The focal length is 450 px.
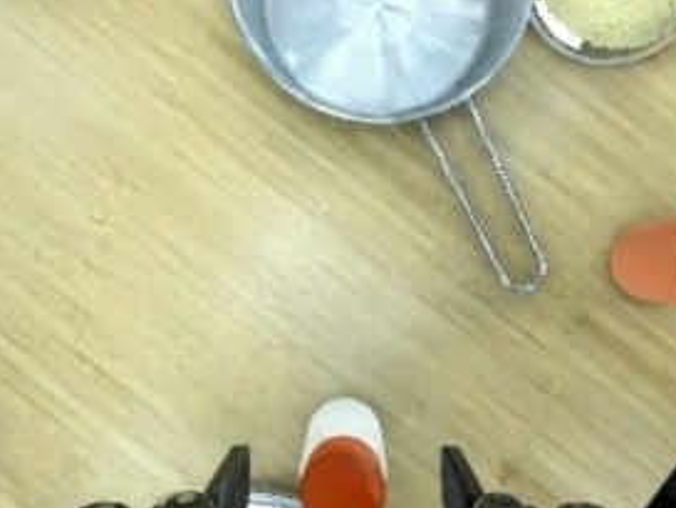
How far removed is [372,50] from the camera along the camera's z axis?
0.201 m

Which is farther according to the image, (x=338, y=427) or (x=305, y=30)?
(x=305, y=30)

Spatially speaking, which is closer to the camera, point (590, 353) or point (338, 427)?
point (338, 427)

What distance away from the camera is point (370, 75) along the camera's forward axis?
0.201 m

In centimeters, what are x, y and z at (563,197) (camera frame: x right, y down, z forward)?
(10.1, -2.5, 19.8)

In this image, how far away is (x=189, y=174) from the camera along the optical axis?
0.203 m

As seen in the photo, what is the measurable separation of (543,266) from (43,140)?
8.73 inches

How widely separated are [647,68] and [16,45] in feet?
0.924

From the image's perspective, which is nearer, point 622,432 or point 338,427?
point 338,427

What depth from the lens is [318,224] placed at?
0.201m

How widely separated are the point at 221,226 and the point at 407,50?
0.113 meters

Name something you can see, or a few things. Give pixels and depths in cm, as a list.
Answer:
- small white bottle (333, 424): 16.6 cm

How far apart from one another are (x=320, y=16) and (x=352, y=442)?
0.579 feet

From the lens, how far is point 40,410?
203 millimetres

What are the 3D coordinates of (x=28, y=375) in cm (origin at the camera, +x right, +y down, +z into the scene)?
(-13.5, 5.3, 20.3)

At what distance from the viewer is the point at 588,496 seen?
19.4 centimetres

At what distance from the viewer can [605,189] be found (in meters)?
0.198

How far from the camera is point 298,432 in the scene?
19.9cm
